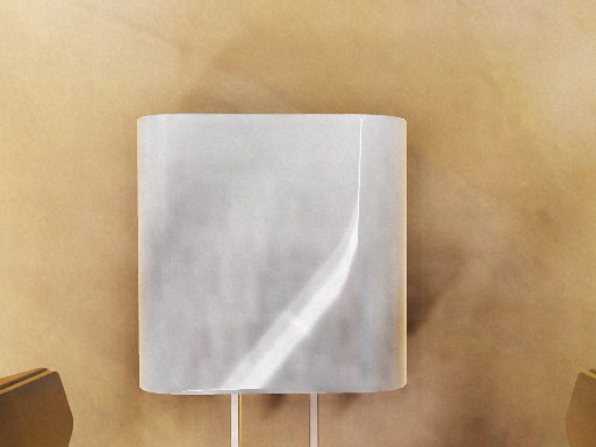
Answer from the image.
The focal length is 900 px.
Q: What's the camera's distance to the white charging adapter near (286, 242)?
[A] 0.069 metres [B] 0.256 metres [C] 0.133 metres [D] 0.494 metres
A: [C]
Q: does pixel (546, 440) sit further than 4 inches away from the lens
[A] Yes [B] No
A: [A]
